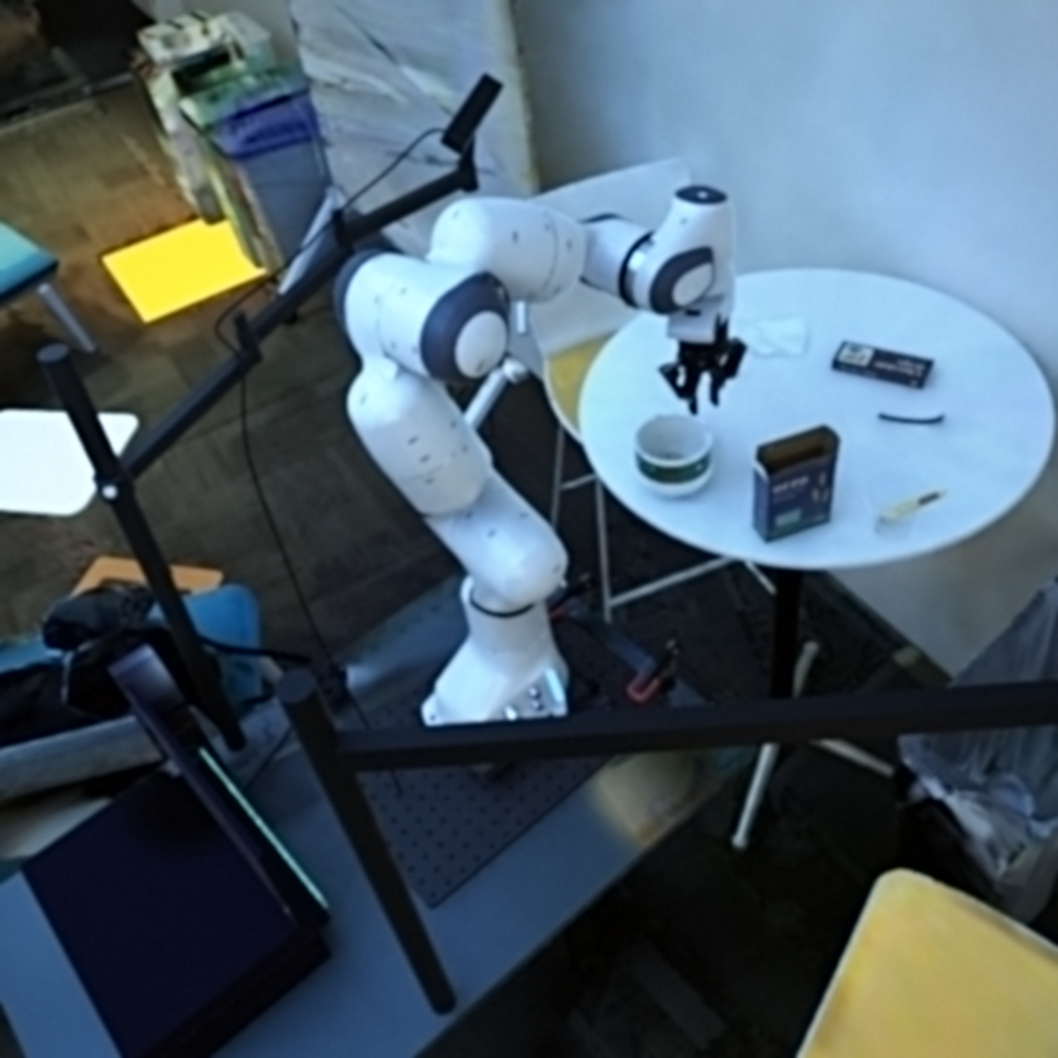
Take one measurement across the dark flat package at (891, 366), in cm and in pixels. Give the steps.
True span ≈ 15.9 cm
Opposite edges: (834, 354), (930, 375)
Span in the image = √((930 − 834)² + (375 − 354)²) = 98 px
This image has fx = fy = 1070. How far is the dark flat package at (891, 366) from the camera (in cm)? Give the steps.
Distance from the camera = focal length × true span / span in the image = 1070 × 15.9 / 98 = 173.6 cm
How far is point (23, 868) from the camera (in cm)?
141.4
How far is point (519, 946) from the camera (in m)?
1.37
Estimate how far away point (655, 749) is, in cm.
91.1
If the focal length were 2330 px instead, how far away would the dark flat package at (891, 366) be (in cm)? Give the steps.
Distance from the camera = focal length × true span / span in the image = 2330 × 15.9 / 98 = 378.0 cm
